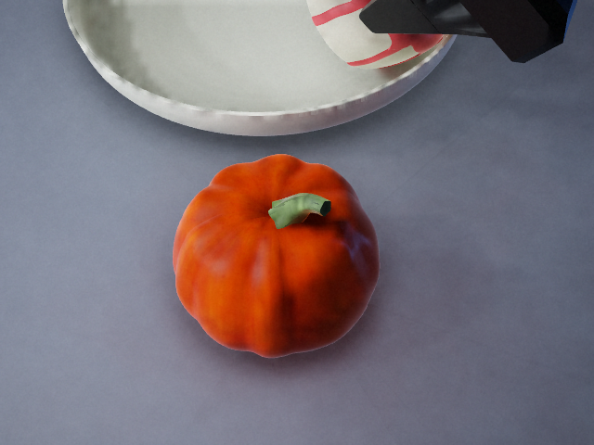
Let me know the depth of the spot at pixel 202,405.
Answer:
About 52.3 cm.
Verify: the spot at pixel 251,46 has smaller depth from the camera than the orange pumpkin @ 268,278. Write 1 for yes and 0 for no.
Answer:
0
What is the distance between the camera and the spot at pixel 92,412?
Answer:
About 52.2 cm.
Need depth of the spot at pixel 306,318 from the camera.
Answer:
About 50.3 cm.
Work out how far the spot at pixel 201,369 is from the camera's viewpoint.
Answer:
About 53.3 cm.
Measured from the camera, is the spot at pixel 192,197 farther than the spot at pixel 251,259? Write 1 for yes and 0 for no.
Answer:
1
